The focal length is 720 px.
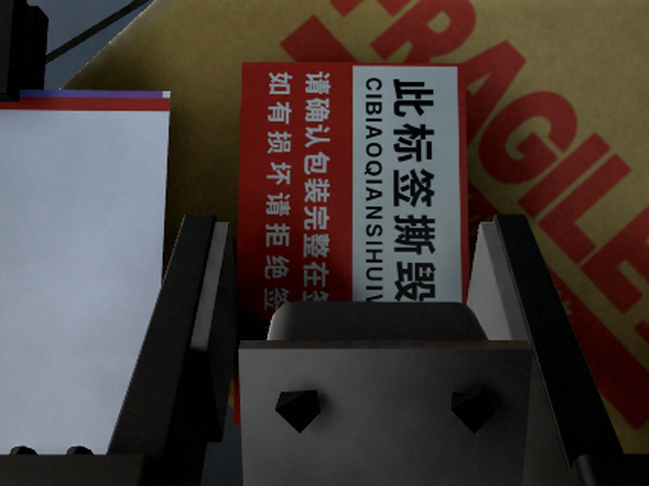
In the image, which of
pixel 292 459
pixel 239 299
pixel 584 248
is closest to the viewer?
pixel 292 459

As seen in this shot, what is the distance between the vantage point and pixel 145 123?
0.578 ft

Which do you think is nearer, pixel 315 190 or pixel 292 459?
pixel 292 459

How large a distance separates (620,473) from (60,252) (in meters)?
0.130

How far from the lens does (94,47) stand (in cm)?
33.5

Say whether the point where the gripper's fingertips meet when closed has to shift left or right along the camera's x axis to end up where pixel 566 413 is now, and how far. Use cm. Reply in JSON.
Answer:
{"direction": "right", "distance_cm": 3.1}

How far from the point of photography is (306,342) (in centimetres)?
6.8

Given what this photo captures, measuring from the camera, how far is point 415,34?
0.659 feet

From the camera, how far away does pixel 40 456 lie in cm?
10.0

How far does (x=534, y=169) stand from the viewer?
195 millimetres

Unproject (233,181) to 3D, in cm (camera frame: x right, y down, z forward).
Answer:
(-2.5, -1.7, 19.8)

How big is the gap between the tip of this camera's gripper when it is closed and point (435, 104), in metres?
0.046

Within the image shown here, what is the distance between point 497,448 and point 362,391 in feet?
0.047

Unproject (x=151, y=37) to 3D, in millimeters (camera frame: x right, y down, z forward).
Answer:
(-49, -58, 204)

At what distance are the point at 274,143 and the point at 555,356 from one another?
84 millimetres

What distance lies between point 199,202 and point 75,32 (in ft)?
0.596

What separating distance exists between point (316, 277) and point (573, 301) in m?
0.072

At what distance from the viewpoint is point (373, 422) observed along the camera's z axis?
68 millimetres

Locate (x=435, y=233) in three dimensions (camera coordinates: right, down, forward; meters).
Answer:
(0.026, -0.002, 0.168)

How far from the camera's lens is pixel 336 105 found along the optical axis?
0.566 feet

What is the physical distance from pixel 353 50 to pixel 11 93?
0.089 metres

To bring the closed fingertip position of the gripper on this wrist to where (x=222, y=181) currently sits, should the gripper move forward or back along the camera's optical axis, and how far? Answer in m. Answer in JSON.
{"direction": "forward", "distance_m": 0.039}

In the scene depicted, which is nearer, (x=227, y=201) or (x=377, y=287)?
(x=377, y=287)

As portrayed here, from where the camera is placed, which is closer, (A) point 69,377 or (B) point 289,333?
(B) point 289,333

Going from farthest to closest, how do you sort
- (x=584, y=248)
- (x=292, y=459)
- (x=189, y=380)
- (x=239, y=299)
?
(x=584, y=248)
(x=239, y=299)
(x=189, y=380)
(x=292, y=459)

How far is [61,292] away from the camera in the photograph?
17.1cm

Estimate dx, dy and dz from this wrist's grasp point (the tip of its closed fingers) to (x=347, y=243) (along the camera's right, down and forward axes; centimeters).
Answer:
(-0.1, -0.5, 0.9)
